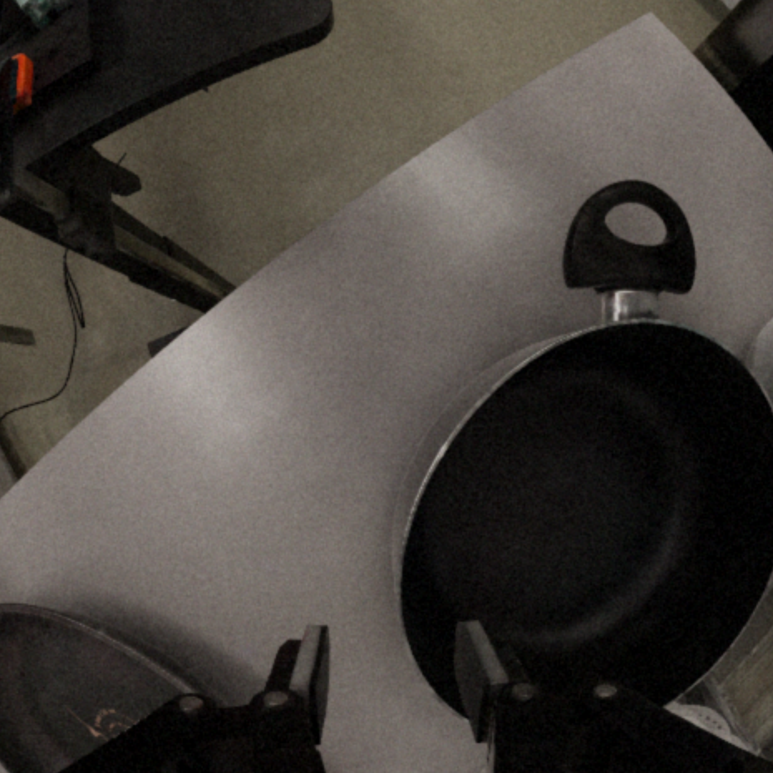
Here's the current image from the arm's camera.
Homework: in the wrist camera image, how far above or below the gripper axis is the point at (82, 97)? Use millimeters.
238 mm up.

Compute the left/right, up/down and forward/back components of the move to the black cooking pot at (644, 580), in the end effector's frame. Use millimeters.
202 mm to the right; 78 mm down; 165 mm forward.

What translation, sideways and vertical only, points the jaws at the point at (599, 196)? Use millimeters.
105 mm to the right; 171 mm up.

